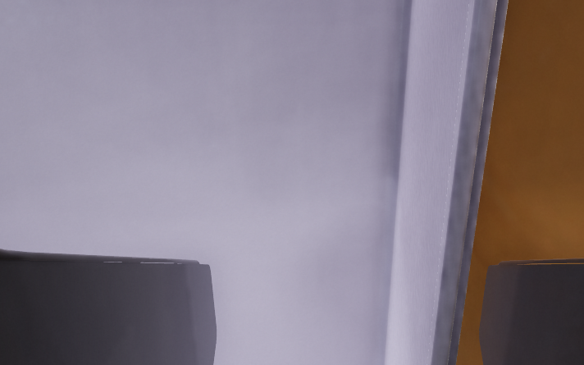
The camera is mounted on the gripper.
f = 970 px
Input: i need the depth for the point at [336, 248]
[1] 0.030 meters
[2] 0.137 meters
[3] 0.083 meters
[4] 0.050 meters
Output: 2
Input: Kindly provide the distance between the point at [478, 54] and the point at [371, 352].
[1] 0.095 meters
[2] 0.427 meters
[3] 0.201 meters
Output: 1
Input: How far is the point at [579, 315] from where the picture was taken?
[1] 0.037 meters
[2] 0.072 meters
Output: 2
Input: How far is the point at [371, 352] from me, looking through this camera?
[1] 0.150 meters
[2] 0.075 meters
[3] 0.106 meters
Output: 1
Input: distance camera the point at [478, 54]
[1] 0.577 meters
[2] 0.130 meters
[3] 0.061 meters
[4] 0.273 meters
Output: 3
